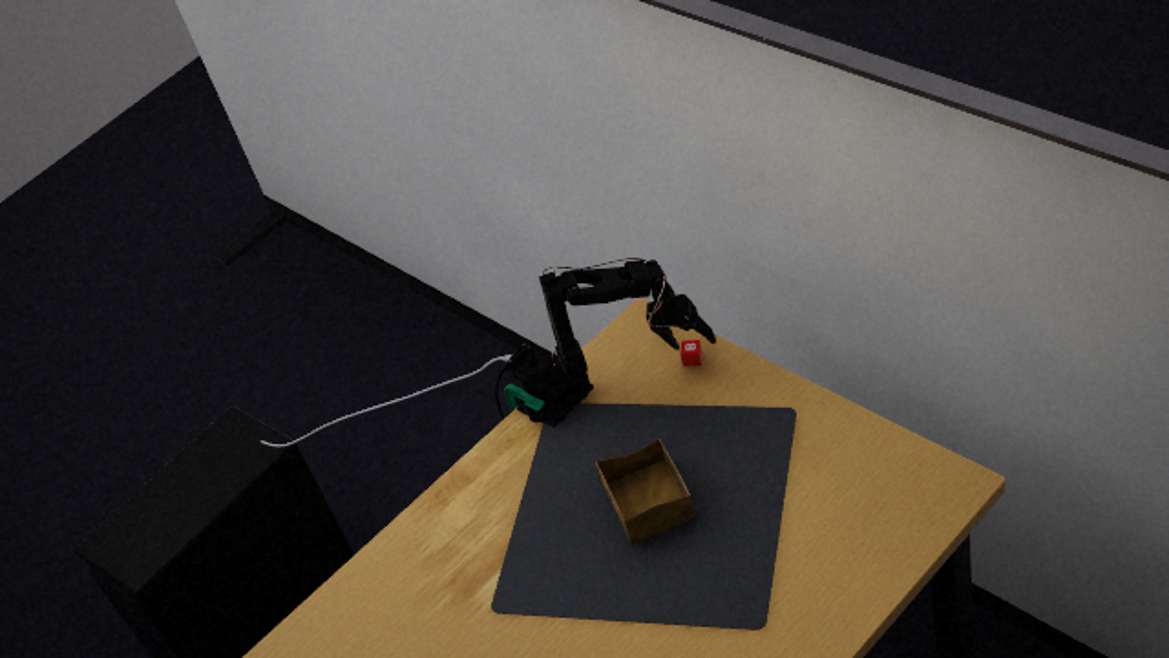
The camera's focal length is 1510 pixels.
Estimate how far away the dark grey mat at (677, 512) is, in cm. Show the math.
Real size ≈ 39.3 cm
Edge pixels: (520, 503), (781, 519)
Size in pixels = sqrt((781 - 520)^2 + (519 - 503)^2) = 261 px
Distance from the camera = focal length * real size / size in pixels = 1510 * 39.3 / 261 = 227.4 cm
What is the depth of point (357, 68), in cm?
321.9
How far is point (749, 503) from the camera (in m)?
2.18
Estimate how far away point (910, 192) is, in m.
2.22
